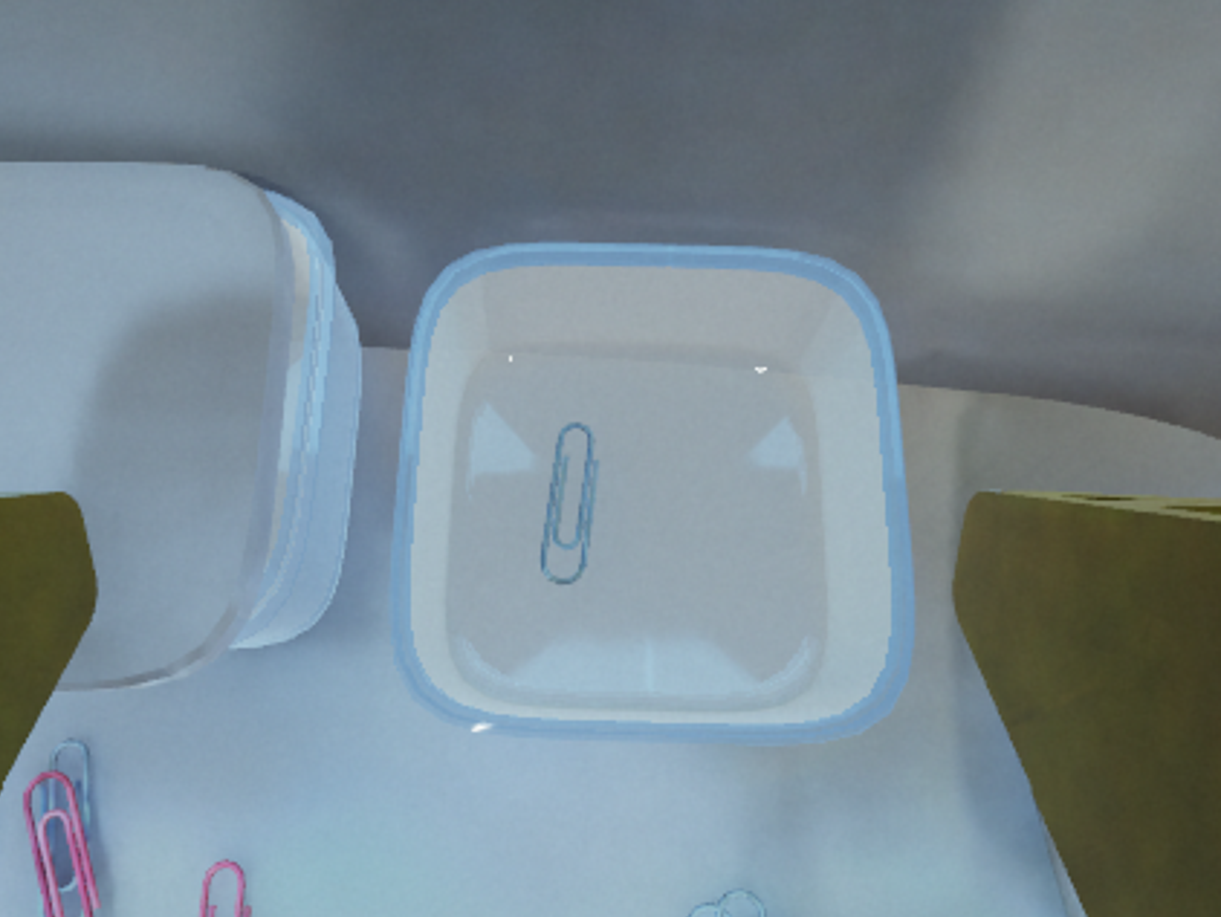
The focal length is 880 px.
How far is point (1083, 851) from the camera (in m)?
0.074
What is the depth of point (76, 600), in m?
0.094
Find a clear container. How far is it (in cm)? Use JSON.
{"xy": [739, 438], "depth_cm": 17.0}
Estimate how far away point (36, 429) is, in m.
0.125
